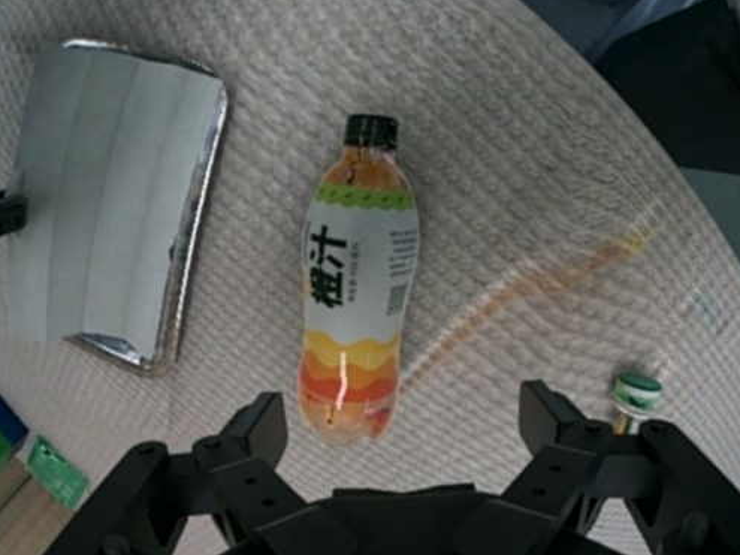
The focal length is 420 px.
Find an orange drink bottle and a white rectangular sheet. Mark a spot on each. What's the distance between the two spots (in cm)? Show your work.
Orange drink bottle: at (337, 377), depth ≈ 24.2 cm
White rectangular sheet: at (99, 139), depth ≈ 21.7 cm
Offset across the image ≈ 22.2 cm
Depth offset = 24.2 - 21.7 = 2.5 cm
Straight-line distance = √(offset across the image² + depth offset²) = √(22.2² + 2.5²) = 22.3 cm
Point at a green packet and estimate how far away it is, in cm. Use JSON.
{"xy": [60, 471], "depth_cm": 37.4}
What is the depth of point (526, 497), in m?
0.067
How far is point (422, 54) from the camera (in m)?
0.241
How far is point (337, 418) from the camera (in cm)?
24.8
